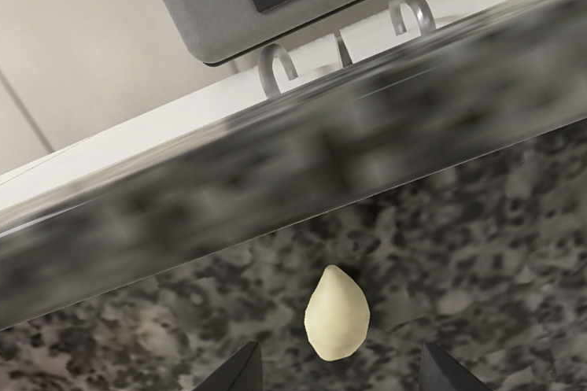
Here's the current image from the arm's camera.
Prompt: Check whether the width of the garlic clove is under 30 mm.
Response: Yep

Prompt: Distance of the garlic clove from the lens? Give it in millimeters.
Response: 129

